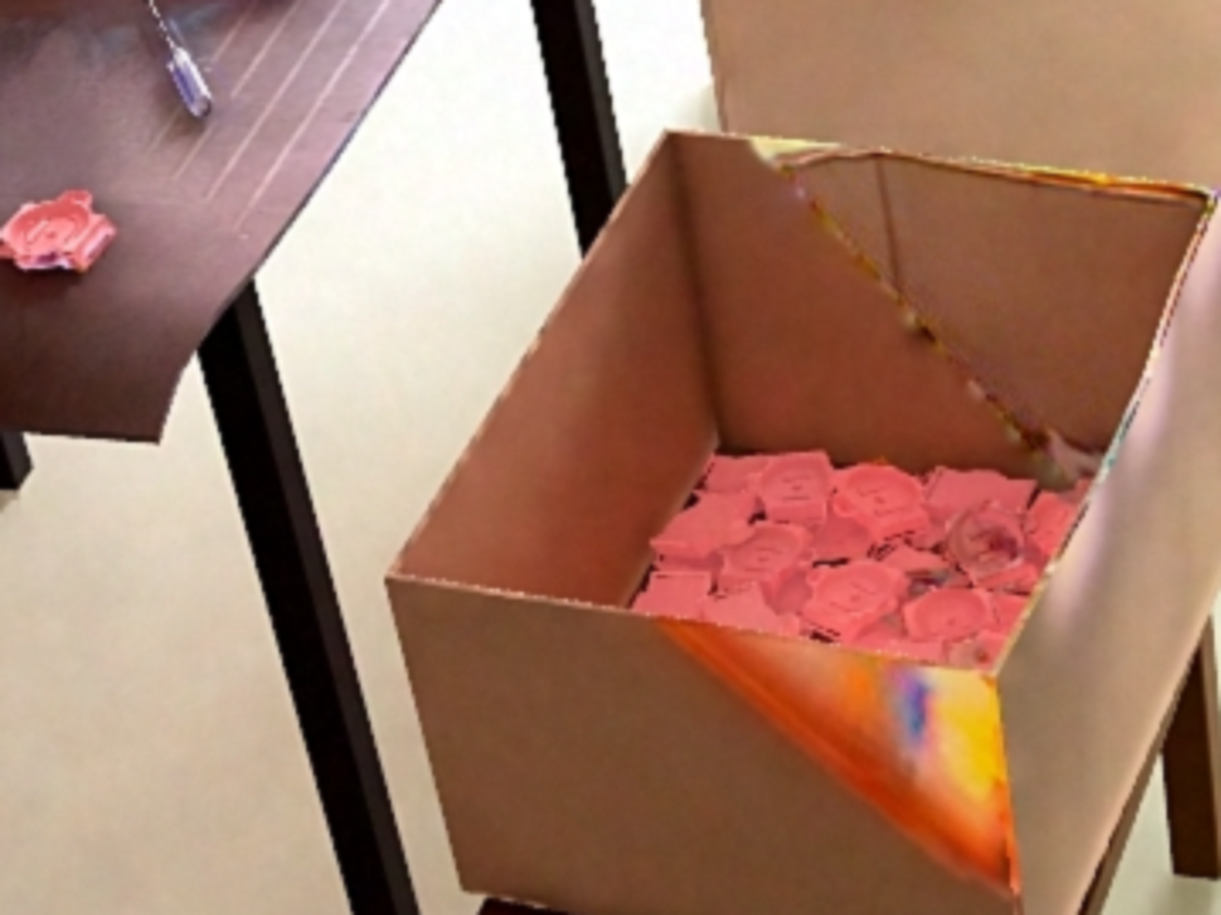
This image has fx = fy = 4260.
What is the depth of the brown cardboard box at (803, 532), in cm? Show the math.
Real size ≈ 41.8 cm
Edges: (456, 461), (1207, 615)
Apparent size = √((1207 − 456)² + (615 − 461)²) = 767 px
Distance = focal length × real size ÷ apparent size = 4260 × 41.8 ÷ 767 = 232.2 cm
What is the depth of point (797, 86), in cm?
287.3
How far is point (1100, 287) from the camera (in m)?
2.313
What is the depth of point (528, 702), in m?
2.170
